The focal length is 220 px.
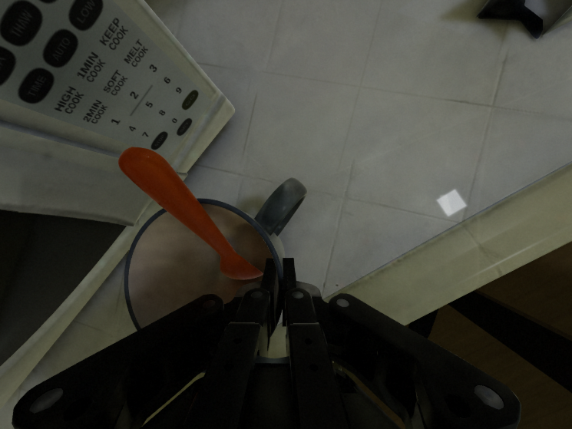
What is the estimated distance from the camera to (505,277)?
0.999 m

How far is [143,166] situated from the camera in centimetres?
9.3

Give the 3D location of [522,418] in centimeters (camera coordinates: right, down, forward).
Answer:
(106.5, 91.8, 98.8)

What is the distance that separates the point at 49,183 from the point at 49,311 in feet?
0.538

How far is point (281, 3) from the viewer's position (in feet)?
0.771

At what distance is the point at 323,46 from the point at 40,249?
289 mm

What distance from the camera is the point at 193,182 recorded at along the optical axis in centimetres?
25.1

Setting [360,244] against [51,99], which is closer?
[51,99]

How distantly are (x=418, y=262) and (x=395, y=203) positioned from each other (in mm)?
59

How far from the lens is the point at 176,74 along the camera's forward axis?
0.142 m

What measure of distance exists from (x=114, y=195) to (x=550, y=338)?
0.760 m

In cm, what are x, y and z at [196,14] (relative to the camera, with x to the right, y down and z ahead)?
(-9.8, -22.0, 25.0)

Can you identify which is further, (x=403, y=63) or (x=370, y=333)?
(x=403, y=63)

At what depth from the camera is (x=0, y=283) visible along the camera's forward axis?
145 mm

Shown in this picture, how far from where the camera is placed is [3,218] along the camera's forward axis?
0.120 m

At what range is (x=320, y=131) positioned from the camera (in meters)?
0.228
